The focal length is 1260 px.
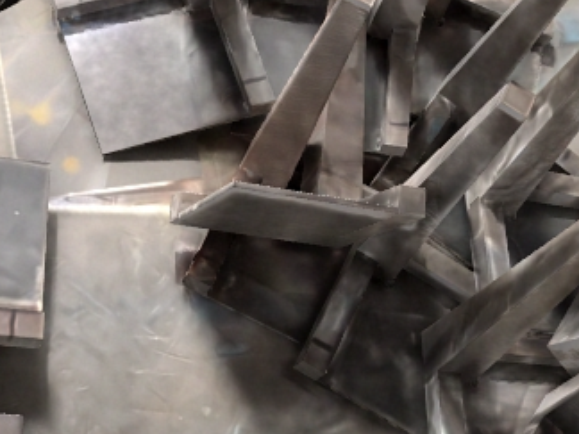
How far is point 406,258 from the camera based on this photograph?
759 mm

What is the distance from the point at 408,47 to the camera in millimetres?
813

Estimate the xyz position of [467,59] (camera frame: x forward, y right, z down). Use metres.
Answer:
(0.805, 0.113, -0.100)

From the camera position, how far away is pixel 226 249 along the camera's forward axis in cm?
75.3

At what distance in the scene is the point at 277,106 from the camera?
0.719 meters

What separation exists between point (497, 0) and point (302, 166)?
0.210 metres

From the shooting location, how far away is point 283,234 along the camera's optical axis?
0.753m

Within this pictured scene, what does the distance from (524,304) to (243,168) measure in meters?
0.202

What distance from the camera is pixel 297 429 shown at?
0.741 m

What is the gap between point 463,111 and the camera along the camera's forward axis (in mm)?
839

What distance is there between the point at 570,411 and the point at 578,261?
0.153m

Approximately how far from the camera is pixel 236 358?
29.42 inches

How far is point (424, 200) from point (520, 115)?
0.082 m

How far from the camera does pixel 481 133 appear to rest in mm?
649

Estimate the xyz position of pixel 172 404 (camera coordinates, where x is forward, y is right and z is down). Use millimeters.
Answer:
(724, -68, 109)

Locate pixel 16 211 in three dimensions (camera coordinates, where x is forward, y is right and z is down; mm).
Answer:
(714, -155, -3)
